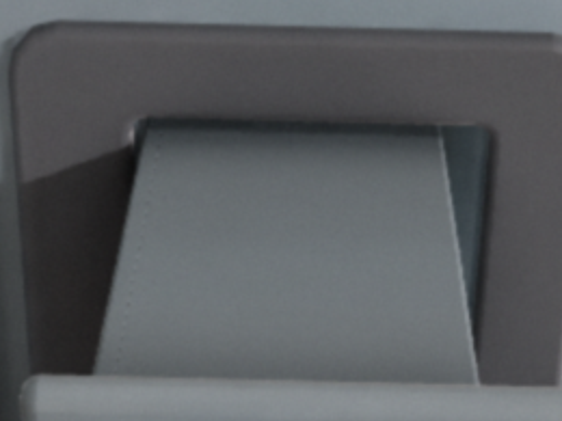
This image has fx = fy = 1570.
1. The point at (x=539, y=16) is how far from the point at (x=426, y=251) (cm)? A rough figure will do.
Approx. 3 cm.
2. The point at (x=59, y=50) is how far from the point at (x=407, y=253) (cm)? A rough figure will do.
Approx. 5 cm.
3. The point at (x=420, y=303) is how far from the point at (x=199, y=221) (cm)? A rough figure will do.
Approx. 3 cm.
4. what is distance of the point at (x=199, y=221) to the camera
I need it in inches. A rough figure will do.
Approx. 7 in.
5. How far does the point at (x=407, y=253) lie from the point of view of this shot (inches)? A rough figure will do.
Approx. 6 in.
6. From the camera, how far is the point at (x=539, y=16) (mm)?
Approx. 179 mm.
